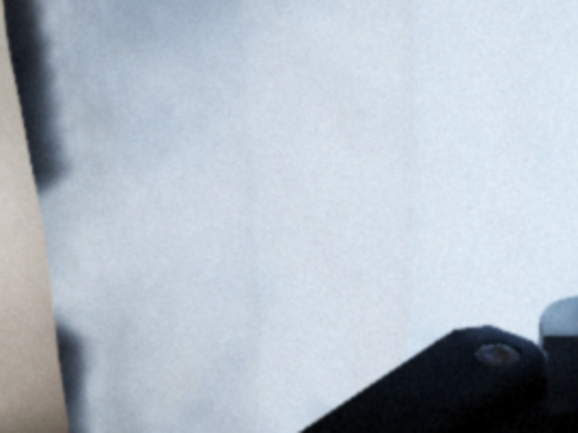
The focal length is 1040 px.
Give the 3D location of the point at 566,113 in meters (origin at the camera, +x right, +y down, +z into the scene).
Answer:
(0.051, -0.019, 0.189)

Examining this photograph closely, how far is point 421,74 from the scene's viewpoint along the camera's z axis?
22.3 cm

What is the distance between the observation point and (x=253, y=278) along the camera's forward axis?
251 millimetres

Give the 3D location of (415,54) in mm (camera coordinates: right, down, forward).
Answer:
(27, -35, 224)

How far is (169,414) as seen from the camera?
0.832ft

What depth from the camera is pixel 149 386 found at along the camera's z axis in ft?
0.82

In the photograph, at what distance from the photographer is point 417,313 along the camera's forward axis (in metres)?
0.24

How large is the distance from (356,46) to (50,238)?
0.266ft

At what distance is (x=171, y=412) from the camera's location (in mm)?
254

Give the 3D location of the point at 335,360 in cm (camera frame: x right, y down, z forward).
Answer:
(1.1, 3.4, 24.6)

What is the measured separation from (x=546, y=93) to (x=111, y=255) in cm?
10.7

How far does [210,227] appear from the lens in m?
0.24

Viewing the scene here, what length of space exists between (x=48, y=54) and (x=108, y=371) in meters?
0.07

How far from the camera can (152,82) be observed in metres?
0.23

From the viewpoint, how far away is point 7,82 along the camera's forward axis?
25.0 centimetres
